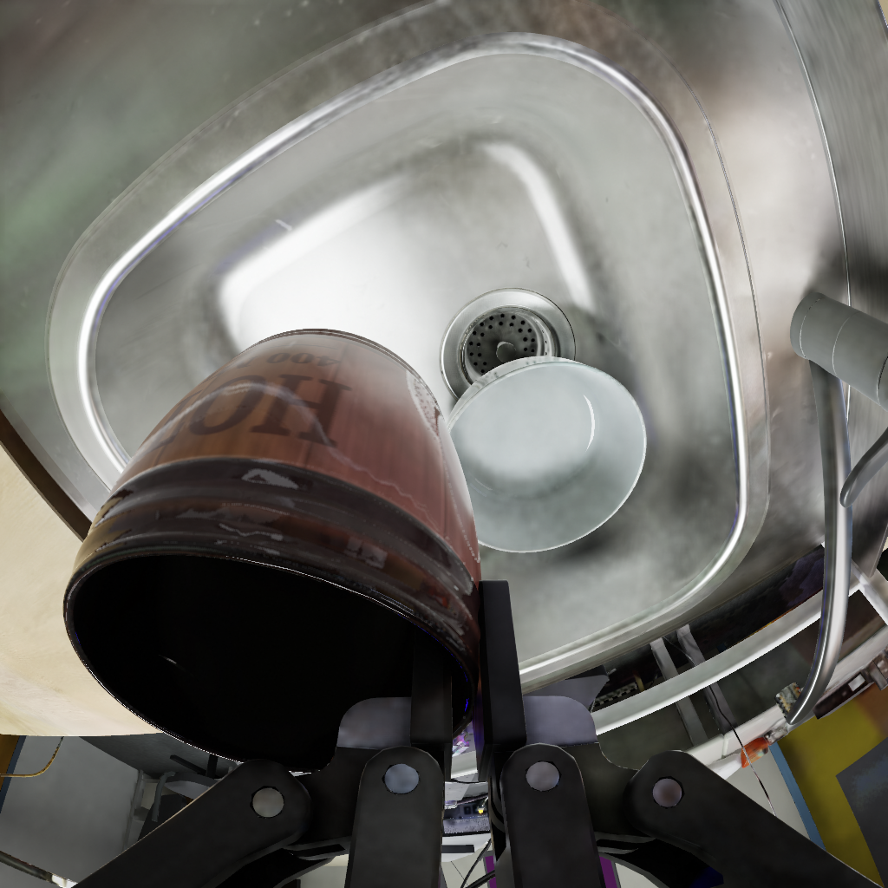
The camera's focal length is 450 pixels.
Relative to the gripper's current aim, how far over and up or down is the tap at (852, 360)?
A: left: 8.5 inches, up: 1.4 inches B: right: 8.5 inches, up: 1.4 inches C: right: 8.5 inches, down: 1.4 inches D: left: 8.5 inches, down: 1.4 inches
B
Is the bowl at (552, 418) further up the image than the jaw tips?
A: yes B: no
A
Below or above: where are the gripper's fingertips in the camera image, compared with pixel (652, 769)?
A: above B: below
A
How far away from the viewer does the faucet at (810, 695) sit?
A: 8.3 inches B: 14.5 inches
A
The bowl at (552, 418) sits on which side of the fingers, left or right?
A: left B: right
B
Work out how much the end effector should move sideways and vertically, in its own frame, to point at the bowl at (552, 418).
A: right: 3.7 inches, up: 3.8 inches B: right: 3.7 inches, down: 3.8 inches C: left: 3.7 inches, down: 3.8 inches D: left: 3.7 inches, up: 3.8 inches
B
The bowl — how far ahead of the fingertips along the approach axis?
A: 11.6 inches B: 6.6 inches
A
